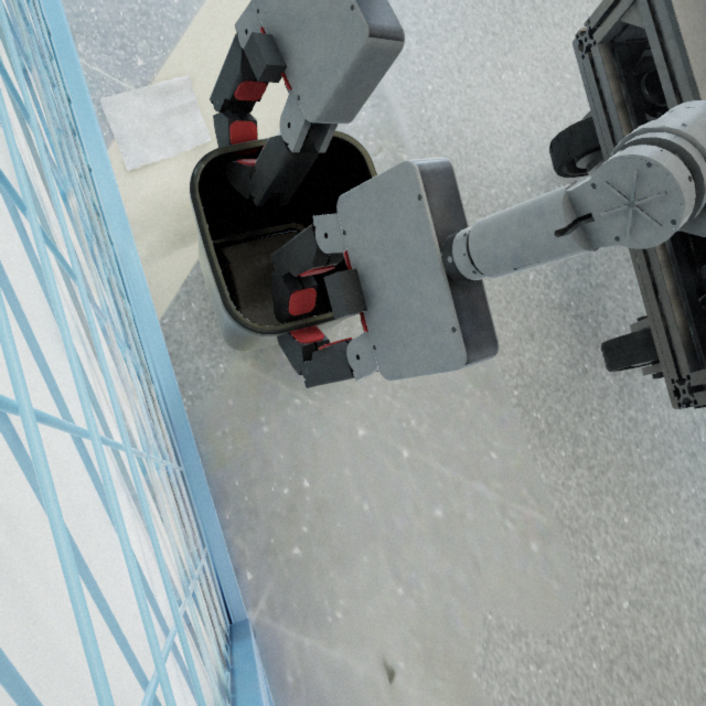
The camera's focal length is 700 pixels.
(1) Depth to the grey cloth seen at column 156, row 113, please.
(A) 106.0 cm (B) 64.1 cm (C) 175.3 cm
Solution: A
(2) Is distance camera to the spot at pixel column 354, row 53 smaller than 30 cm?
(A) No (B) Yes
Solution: A
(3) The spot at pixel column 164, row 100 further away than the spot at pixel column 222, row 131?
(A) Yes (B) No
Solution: A
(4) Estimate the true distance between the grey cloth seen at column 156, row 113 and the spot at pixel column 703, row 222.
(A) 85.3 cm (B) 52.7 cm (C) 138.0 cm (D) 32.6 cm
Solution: A
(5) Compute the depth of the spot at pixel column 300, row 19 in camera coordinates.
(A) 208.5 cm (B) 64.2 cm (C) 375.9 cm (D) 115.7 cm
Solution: B
